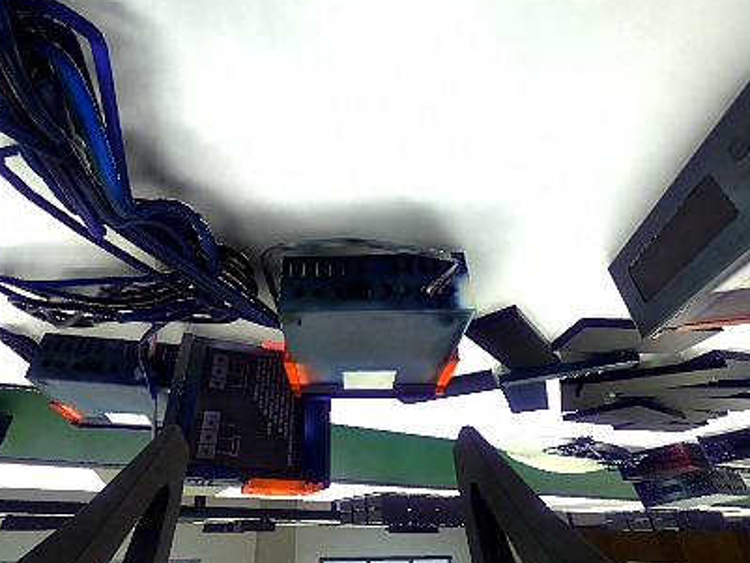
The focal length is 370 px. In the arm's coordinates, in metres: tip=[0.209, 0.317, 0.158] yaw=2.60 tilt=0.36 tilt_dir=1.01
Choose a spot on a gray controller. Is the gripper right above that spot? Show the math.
Gray controller: at (410, 326)
Where the gripper would land: (324, 250)
Gap right in the picture: about 0.033 m
Gap up in the picture: about -0.010 m
Picture right, in the arm's axes = (cos(yaw), sin(yaw)) = (cos(2.60), sin(2.60)) = (-0.857, 0.516)
Picture up, in the arm's axes = (-sin(yaw), cos(yaw)) = (-0.516, -0.857)
Move = gap right * picture right + gap up * picture up = 0.033 * (-0.857, 0.516) + (-0.010) * (-0.516, -0.857) = (-0.023, 0.026) m
New position = tip + move = (0.209, 0.317) + (-0.023, 0.026) = (0.186, 0.343) m
Distance to move = sqrt((-0.023)^2 + 0.026^2) = 0.035 m
Lined up (within 0.02 m)? 0.035 >= 0.02, so no
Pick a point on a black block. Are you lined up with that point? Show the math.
Black block: at (655, 412)
Where the gripper would land: (324, 250)
Gap right in the picture: about 0.253 m
Gap up in the picture: about -0.169 m
Picture right, in the arm's axes = (cos(yaw), sin(yaw)) = (cos(2.60), sin(2.60)) = (-0.857, 0.516)
Picture up, in the arm's axes = (-sin(yaw), cos(yaw)) = (-0.516, -0.857)
Move = gap right * picture right + gap up * picture up = 0.253 * (-0.857, 0.516) + (-0.169) * (-0.516, -0.857) = (-0.130, 0.275) m
New position = tip + move = (0.209, 0.317) + (-0.130, 0.275) = (0.079, 0.592) m
Distance to move = sqrt((-0.130)^2 + 0.275^2) = 0.304 m
Lined up (within 0.02 m)? 0.304 >= 0.02, so no
